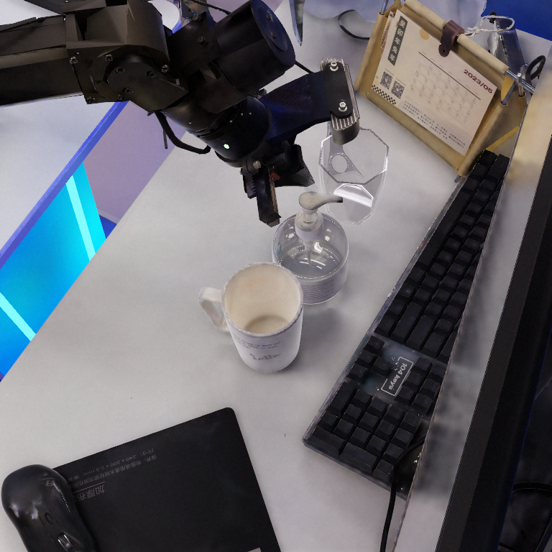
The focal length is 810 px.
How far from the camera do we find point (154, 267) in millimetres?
982

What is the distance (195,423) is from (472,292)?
1.084ft

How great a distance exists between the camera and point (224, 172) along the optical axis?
1.040 metres

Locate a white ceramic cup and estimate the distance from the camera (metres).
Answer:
(250,312), 0.918 metres

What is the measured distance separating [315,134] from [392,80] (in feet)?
0.390

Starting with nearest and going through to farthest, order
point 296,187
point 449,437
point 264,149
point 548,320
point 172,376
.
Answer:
1. point 449,437
2. point 548,320
3. point 264,149
4. point 172,376
5. point 296,187

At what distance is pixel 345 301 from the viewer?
3.117 feet

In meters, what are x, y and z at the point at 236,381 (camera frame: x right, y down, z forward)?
(-0.045, 0.118, 0.911)

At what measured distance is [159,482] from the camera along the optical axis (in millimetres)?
861

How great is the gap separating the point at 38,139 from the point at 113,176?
862mm

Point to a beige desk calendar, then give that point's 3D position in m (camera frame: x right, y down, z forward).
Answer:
(435, 56), at (0.188, -0.259, 0.960)

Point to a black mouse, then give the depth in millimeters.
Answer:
(51, 507), 814 millimeters

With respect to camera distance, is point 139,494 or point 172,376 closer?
point 139,494

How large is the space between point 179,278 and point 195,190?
4.91 inches

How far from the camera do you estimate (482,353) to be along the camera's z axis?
437 mm

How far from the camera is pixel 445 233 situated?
943mm

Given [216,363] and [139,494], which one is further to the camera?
[216,363]

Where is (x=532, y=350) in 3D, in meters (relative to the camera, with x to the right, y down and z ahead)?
(0.168, 0.049, 0.534)

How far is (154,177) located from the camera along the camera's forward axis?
1.041 meters

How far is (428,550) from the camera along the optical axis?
1.269 ft
